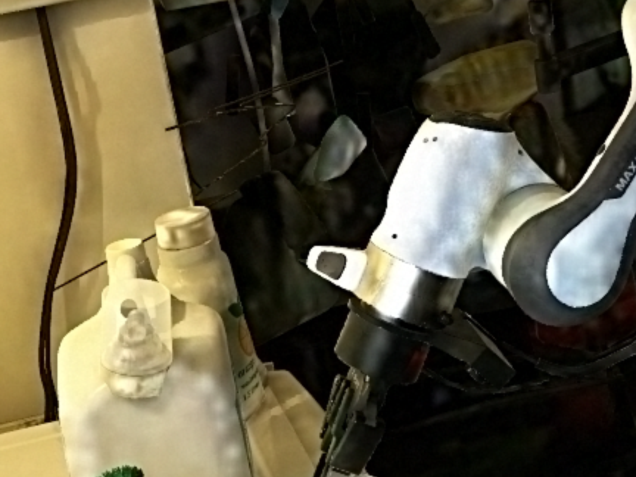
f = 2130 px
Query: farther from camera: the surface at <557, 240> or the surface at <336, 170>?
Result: the surface at <336, 170>
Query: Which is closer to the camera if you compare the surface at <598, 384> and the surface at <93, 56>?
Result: the surface at <93, 56>
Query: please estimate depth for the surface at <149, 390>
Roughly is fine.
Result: 1.9 m
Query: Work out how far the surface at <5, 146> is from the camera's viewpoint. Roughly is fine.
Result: 2.4 m
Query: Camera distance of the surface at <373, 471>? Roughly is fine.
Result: 2.9 m
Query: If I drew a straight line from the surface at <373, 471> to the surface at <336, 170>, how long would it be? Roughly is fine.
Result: 0.5 m
